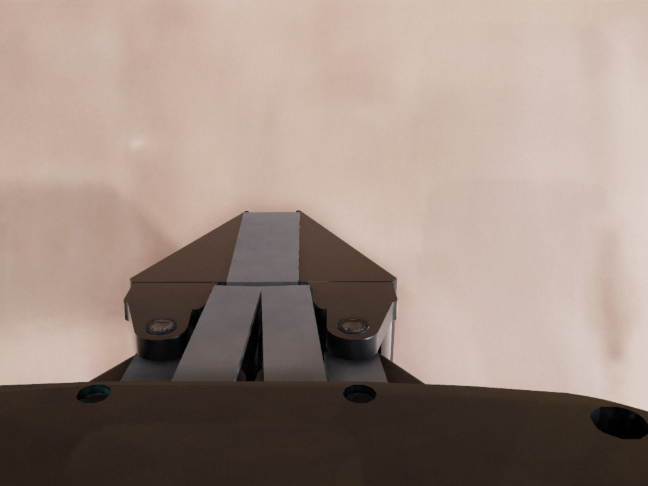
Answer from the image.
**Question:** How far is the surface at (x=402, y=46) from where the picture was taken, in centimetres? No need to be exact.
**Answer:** I'd say 19 cm.

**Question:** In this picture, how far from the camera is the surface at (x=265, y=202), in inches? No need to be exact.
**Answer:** Its depth is about 7 in.

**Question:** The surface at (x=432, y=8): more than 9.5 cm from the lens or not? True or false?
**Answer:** True

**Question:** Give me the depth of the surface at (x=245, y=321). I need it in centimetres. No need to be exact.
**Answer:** I'd estimate 11 cm.

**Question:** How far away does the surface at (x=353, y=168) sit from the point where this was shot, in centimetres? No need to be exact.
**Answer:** It's 18 cm away.

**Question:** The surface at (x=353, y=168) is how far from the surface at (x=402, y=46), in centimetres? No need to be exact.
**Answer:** Roughly 4 cm in a straight line.

